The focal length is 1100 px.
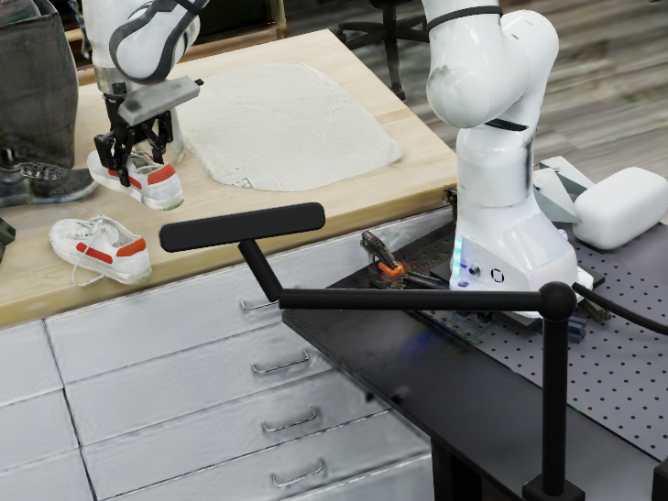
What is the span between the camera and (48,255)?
6.224 feet

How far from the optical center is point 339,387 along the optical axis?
2.125 m

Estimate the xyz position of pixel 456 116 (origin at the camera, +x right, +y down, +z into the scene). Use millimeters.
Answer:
(163, -177, 1458)

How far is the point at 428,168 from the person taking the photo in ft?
6.651

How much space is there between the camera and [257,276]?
3.747 feet

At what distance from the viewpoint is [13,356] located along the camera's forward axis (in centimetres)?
184.1

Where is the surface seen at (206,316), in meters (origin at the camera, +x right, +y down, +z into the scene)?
(-0.223, 0.116, 1.925)

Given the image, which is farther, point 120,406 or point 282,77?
point 282,77

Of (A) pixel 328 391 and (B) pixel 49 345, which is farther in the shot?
(A) pixel 328 391

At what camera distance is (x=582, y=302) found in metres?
1.646

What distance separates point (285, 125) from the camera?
7.285 ft

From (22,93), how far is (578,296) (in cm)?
110.5

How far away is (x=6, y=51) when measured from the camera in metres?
2.018

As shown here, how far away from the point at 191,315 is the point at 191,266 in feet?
0.314

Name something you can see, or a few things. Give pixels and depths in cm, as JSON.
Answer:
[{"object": "pale cloth", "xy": [269, 140], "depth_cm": 217.1}, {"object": "cabinet drawer", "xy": [110, 329], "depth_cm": 187.0}]

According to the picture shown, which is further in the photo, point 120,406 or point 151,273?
point 120,406

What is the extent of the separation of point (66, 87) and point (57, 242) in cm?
36.1

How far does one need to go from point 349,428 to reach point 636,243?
0.701 m
